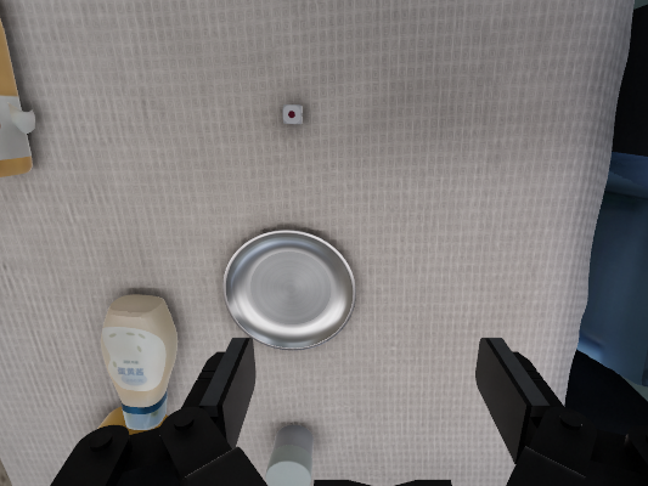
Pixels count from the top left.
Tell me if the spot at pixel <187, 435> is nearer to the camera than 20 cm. Yes
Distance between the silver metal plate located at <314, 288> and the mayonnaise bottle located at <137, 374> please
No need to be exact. 20 cm
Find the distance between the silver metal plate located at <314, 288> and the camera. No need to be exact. 41 cm
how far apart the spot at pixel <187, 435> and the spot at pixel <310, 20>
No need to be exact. 34 cm
